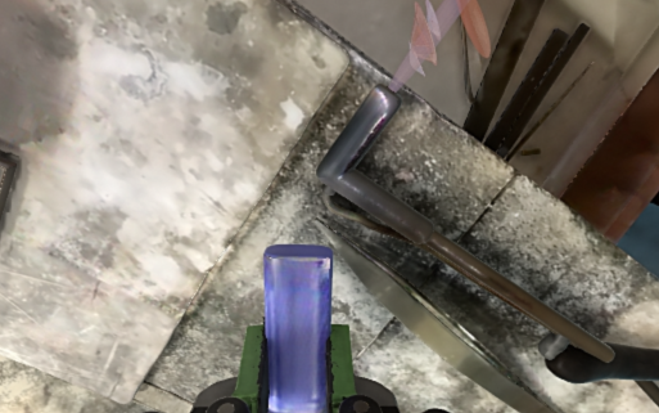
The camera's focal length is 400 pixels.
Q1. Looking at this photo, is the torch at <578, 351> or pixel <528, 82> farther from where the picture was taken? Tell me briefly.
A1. Pixel <528, 82>.

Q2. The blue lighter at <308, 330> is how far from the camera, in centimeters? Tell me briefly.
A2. Close to 13.9 centimetres.

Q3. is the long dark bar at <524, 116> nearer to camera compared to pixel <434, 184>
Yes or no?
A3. No.

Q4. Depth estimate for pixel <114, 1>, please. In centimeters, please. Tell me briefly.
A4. It's roughly 14.9 centimetres from the lens.

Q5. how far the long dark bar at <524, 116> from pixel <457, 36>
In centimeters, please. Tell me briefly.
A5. 9.9 centimetres

